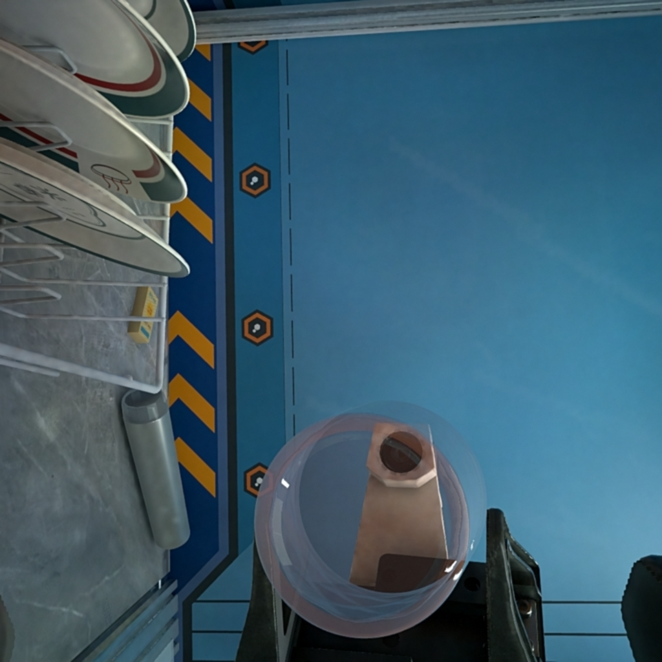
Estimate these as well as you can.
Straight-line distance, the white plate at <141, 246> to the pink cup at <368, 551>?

About 27.4 cm, straight-line.

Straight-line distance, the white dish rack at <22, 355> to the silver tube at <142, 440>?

About 39.1 cm, straight-line.

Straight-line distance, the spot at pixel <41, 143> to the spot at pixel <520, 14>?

About 63.4 cm, straight-line.

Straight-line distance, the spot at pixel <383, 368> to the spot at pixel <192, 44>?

About 50.1 cm, straight-line.

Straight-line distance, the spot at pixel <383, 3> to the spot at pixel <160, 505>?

About 66.5 cm, straight-line.

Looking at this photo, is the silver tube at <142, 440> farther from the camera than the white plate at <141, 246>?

Yes.

